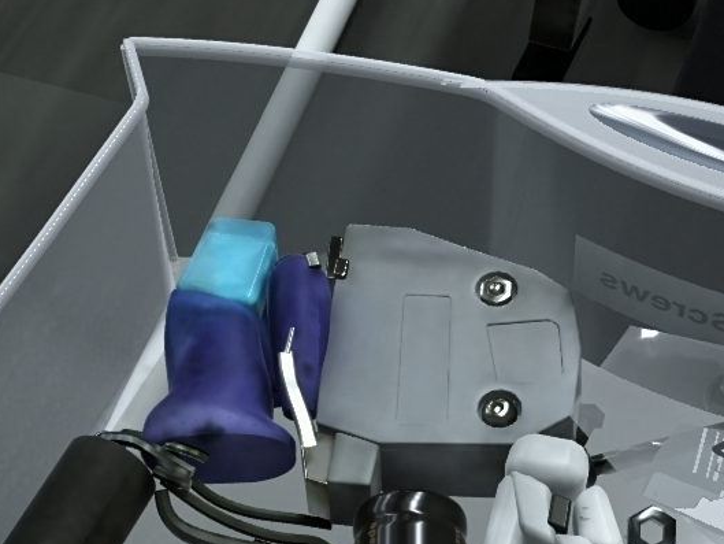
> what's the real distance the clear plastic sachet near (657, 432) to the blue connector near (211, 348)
0.058m.
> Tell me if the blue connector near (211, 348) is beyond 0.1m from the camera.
Yep.
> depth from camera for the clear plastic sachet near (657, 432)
0.222m.
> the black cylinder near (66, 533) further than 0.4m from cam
Nope.
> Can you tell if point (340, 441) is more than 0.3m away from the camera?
Nope.
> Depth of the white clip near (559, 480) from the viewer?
0.215m.
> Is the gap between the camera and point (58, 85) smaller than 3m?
Yep.
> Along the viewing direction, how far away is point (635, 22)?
1.648m.
